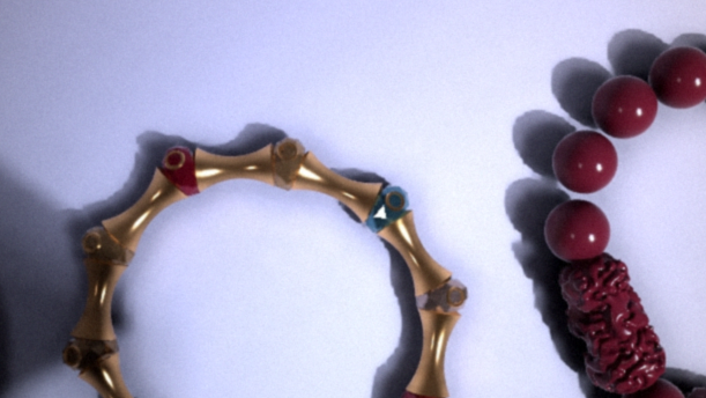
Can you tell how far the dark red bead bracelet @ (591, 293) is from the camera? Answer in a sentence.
Measured from the camera, the dark red bead bracelet @ (591, 293) is 5.8 inches away.

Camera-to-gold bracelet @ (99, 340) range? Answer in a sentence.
The camera sees the gold bracelet @ (99, 340) at a depth of 5.9 inches.

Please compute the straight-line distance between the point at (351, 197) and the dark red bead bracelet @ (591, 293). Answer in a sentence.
The distance from the point at (351, 197) to the dark red bead bracelet @ (591, 293) is 1.8 inches.

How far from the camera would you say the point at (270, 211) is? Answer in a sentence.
The estimated depth of the point at (270, 211) from the camera is 6.2 inches.

